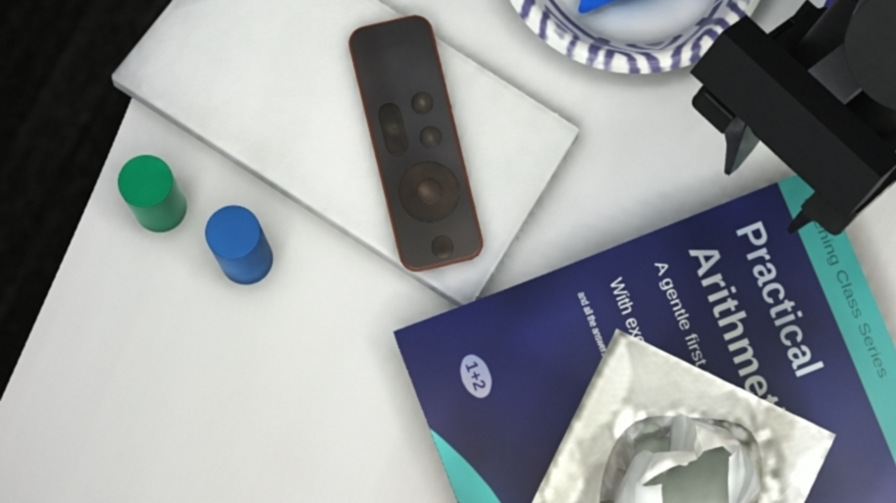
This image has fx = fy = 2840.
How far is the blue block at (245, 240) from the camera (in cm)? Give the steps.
Physical span ≈ 2.8 cm
Opposite edges: (214, 257), (263, 232)
Span in pixels = √((263 − 214)² + (257 − 232)²) = 55 px
Depth = focal length × physical span ÷ span in pixels = 2840 × 2.8 ÷ 55 = 144.6 cm
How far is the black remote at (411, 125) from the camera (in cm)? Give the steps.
Physical span ≈ 13.9 cm
Opposite edges: (386, 20), (445, 265)
Span in pixels = √((445 − 386)² + (265 − 20)²) = 252 px
Depth = focal length × physical span ÷ span in pixels = 2840 × 13.9 ÷ 252 = 156.7 cm
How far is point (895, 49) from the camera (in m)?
1.153
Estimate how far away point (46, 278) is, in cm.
231.1
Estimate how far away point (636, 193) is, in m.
1.533
